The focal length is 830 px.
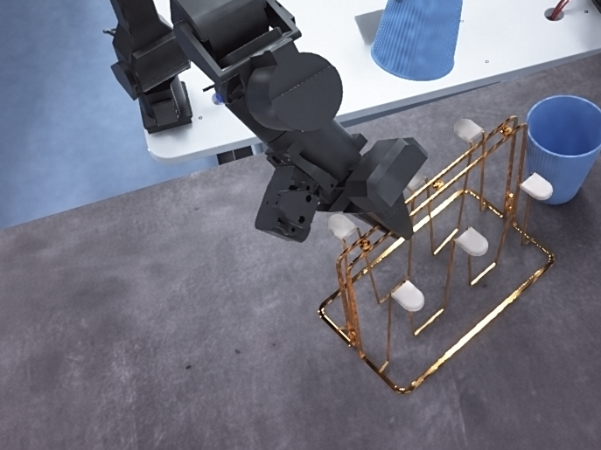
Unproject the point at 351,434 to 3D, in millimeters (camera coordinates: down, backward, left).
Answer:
(208, -828, -50)

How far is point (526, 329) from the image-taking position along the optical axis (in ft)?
2.851

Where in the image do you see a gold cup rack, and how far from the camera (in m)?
[474, 238], 0.762 m

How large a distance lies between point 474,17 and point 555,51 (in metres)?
0.119

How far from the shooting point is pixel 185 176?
1020 mm

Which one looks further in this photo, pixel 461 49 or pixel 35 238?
pixel 461 49

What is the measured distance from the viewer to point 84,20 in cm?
231.4

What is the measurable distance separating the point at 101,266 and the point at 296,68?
46.3 cm

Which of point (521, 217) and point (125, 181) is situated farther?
point (125, 181)

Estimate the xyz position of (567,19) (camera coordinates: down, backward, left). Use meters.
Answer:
(-0.271, -1.102, -0.352)

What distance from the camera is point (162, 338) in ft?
2.968

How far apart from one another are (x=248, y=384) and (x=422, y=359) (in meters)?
0.181

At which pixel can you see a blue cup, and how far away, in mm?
[421,44], 781 mm

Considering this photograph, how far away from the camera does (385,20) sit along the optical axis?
795mm

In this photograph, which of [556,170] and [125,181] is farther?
[125,181]

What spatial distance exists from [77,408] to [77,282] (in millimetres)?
153

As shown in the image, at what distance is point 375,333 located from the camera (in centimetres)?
88.3

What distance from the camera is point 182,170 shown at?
199.4 centimetres

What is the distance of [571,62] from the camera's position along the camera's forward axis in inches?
41.53
